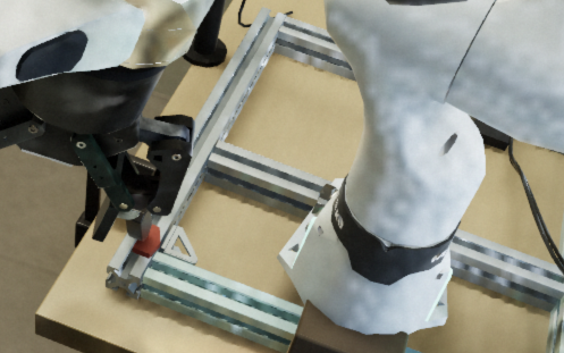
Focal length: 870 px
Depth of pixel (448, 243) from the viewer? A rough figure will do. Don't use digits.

thirty-two inches

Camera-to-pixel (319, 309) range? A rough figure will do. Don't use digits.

thirty-five inches

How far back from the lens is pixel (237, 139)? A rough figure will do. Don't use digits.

forty-four inches

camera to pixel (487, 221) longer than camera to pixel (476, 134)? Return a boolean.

true

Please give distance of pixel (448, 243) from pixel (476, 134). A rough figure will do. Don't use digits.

four inches

